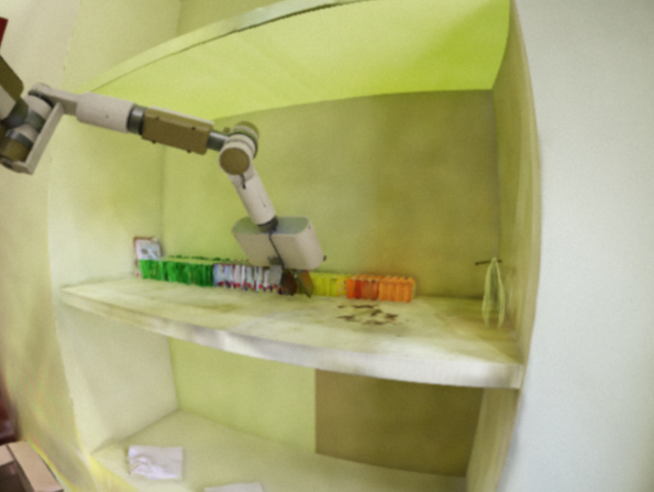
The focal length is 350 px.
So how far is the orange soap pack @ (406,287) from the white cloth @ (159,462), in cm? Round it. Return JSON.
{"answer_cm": 73}
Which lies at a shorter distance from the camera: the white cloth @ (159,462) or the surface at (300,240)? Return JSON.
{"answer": "surface at (300,240)"}
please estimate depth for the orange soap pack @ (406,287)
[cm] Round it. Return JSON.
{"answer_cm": 64}
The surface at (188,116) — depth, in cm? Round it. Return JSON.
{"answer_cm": 49}
